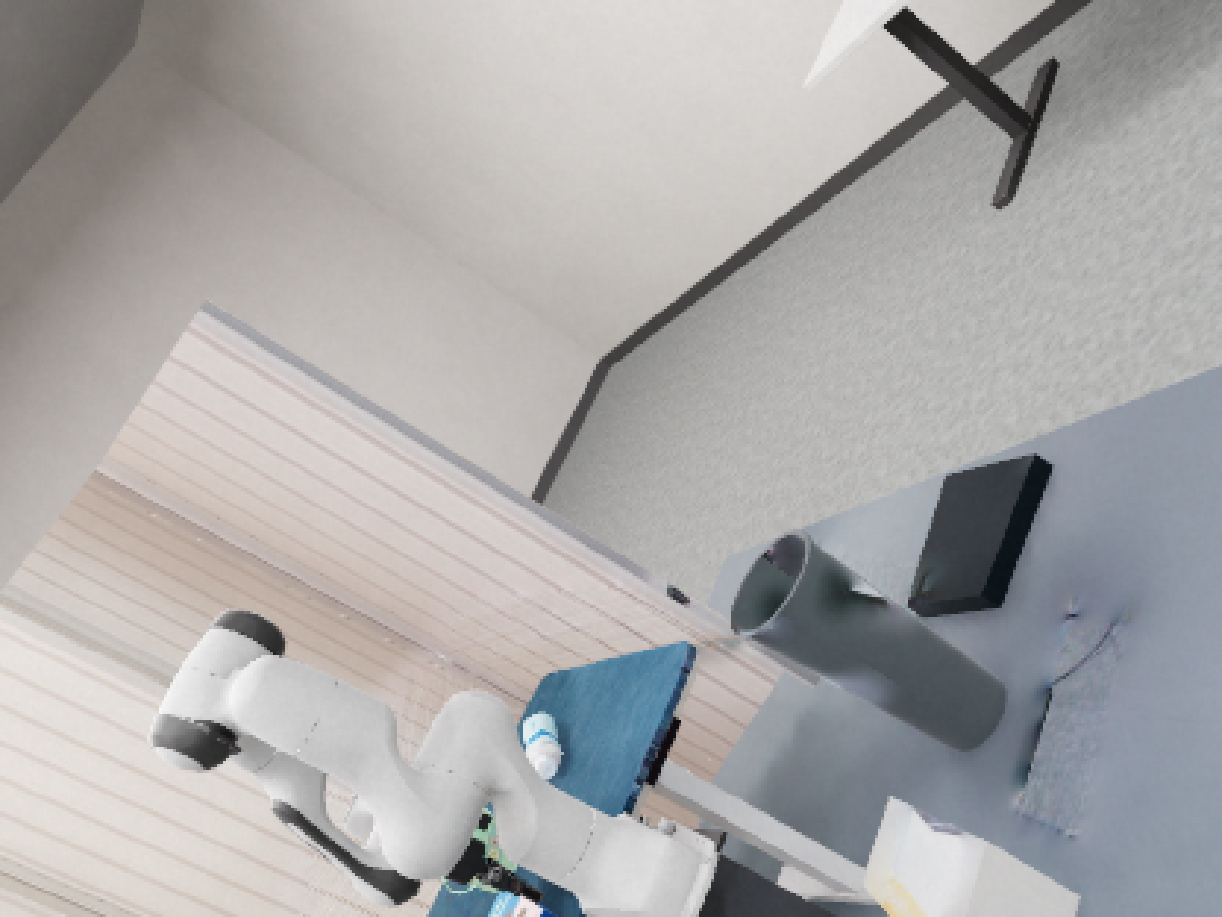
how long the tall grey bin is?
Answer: It's 0.59 m long.
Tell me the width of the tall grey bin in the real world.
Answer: The tall grey bin: about 0.20 m.
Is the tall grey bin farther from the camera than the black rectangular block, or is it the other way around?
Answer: Looks like the black rectangular block.
